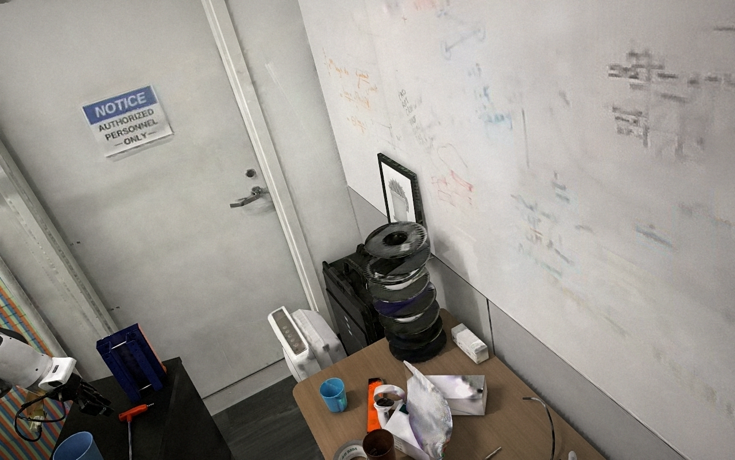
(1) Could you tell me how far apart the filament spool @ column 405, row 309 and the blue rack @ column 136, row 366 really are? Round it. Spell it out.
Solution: eighty-two centimetres
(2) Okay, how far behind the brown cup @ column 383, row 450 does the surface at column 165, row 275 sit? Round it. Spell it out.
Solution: one hundred three centimetres
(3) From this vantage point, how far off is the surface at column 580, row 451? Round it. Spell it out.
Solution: one hundred thirty-seven centimetres
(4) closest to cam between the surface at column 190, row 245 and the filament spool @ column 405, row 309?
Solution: the filament spool @ column 405, row 309
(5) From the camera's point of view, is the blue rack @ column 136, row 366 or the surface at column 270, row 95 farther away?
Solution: the surface at column 270, row 95
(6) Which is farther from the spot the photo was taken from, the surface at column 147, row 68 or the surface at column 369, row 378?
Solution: the surface at column 147, row 68
